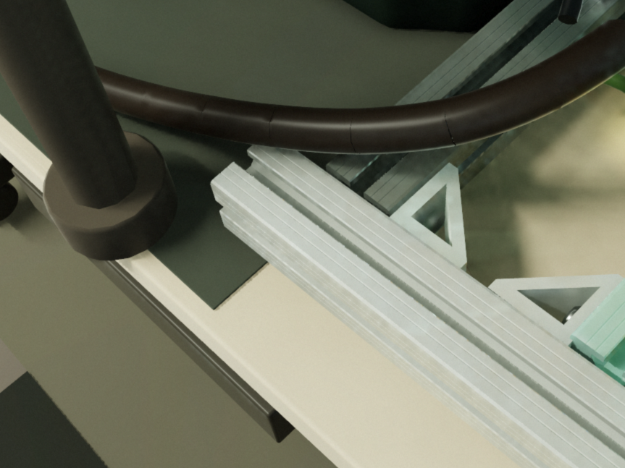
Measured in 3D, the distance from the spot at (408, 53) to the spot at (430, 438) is 20.9 centimetres.
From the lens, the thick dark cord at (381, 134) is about 35.8 centimetres away.
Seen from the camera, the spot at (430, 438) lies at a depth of 36.4 centimetres.
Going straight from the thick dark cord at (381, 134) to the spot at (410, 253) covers 5.0 centimetres.
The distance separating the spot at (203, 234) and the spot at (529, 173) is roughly 15.6 centimetres.
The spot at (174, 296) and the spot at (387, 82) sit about 15.7 centimetres from each other.
